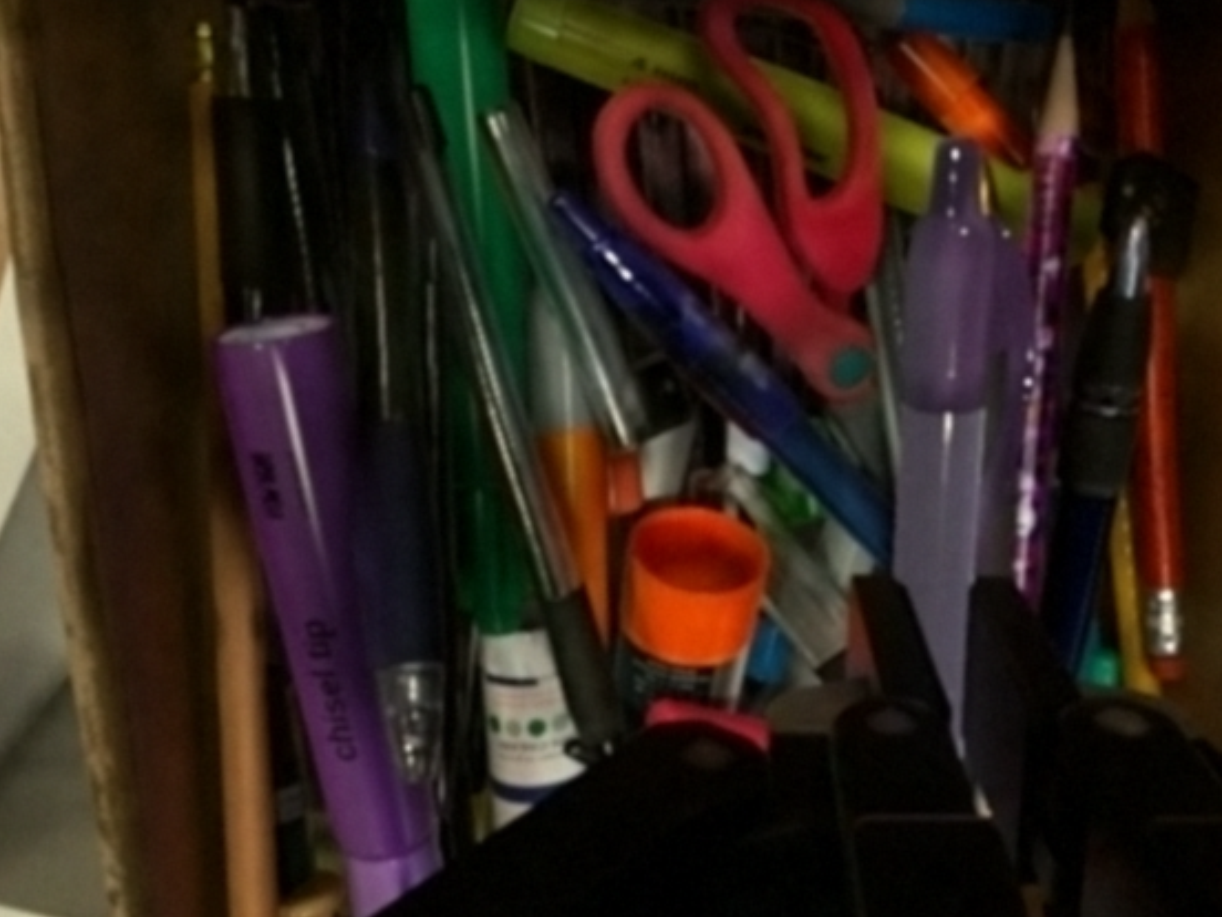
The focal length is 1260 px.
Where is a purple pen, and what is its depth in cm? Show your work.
Location: (937, 512)
Edges: (901, 442), (1020, 450)
Size in the image = sqrt((1020 - 901)^2 + (450 - 442)^2) = 119 px
True size: about 1.5 cm
Depth = focal length * true size / size in the image = 1260 * 1.5 / 119 = 15.9 cm
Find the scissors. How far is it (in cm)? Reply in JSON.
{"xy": [762, 273], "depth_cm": 22.5}
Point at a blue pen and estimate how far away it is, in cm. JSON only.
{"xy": [707, 337], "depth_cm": 22.0}
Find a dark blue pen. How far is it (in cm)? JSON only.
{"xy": [388, 545], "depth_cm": 19.5}
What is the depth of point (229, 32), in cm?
19.9
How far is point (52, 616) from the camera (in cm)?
32.8
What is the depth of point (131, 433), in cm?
19.9
